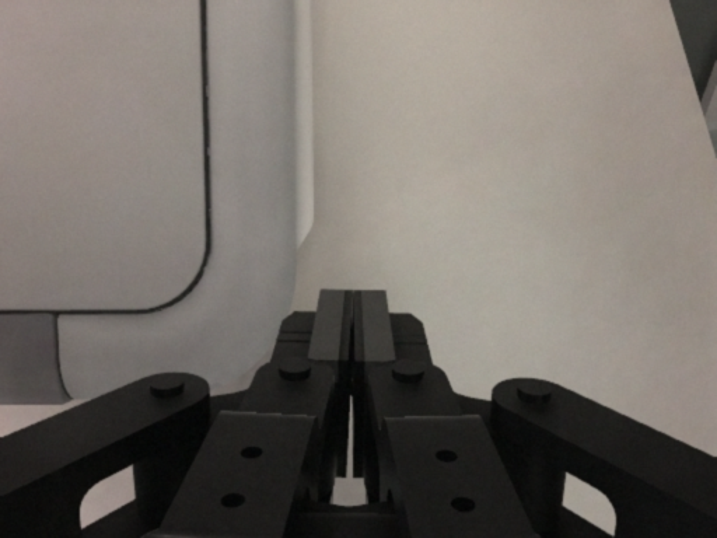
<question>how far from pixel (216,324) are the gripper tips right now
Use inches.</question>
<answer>1.9 in</answer>
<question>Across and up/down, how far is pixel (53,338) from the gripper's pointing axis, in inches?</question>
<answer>Left by 2.9 in and down by 0.5 in</answer>
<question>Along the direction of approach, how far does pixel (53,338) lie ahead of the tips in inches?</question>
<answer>1.3 in</answer>
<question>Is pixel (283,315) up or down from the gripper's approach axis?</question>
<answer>Down</answer>
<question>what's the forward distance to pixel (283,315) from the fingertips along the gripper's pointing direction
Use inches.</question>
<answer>1.7 in</answer>
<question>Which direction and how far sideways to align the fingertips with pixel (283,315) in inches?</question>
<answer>Left by 0.7 in</answer>
